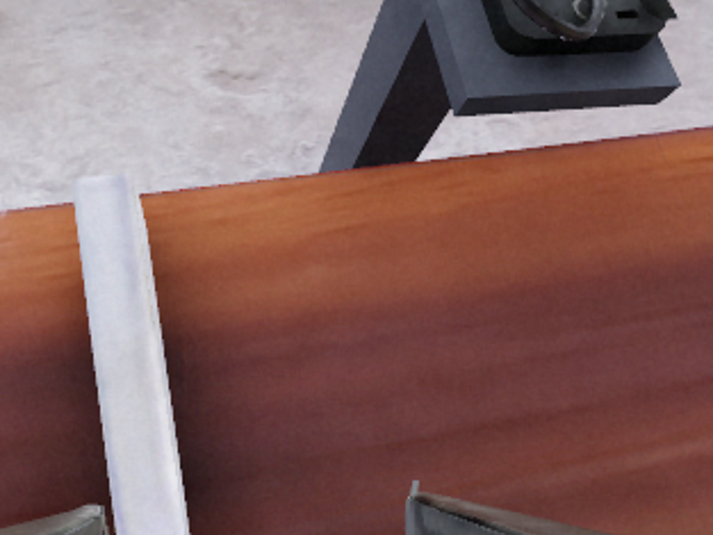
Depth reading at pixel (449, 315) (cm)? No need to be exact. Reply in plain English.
Somewhere near 19 cm.
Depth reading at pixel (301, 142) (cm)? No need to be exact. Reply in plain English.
Somewhere near 127 cm.
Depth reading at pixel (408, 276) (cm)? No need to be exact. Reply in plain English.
Somewhere near 19 cm.
